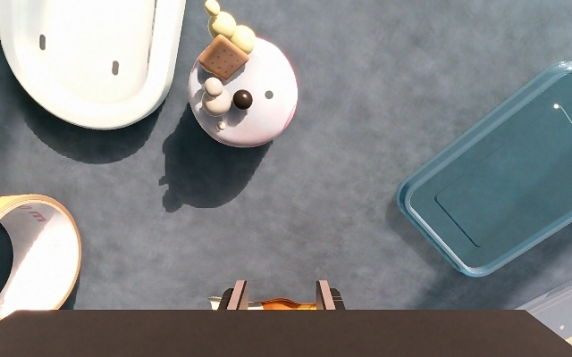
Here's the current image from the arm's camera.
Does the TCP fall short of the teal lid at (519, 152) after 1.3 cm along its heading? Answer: Yes.
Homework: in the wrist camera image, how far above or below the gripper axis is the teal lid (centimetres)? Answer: 9.3 cm up.
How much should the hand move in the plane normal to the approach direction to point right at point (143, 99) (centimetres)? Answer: 8.9 cm left, then 12.8 cm up.
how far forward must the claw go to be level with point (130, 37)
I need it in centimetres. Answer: 1.9 cm.
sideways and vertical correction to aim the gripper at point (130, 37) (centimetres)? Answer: 9.6 cm left, then 16.6 cm up.
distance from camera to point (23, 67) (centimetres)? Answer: 19.9 cm.
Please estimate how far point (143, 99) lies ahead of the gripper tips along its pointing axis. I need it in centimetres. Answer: 1.5 cm.
